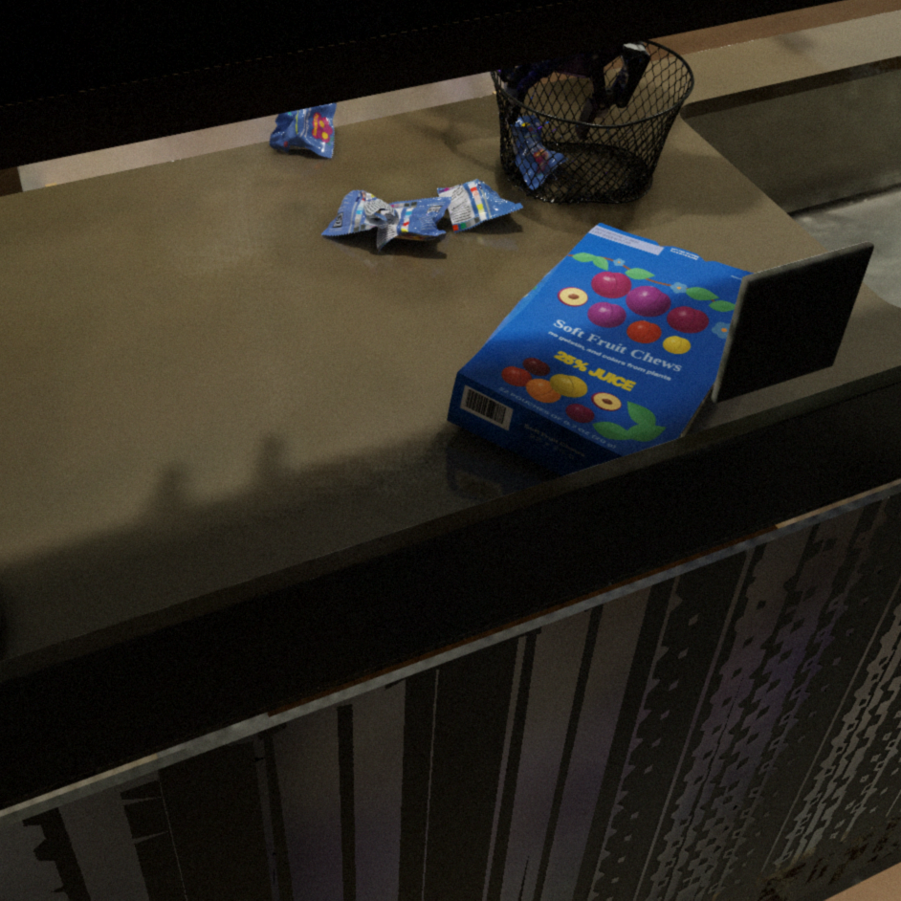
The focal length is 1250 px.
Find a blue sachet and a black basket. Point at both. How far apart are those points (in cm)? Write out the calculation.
Blue sachet: pixel (465, 200), depth ≈ 120.4 cm
Black basket: pixel (643, 184), depth ≈ 124.5 cm
Difference in the image plane ≈ 17.9 cm
Depth difference = 124.5 - 120.4 = 4.1 cm
Total distance = √(difference in the image plane² + depth difference²) = √(17.9² + 4.1²) = 18.4 cm
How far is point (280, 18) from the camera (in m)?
0.517
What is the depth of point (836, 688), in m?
1.261
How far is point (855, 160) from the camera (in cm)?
158.5
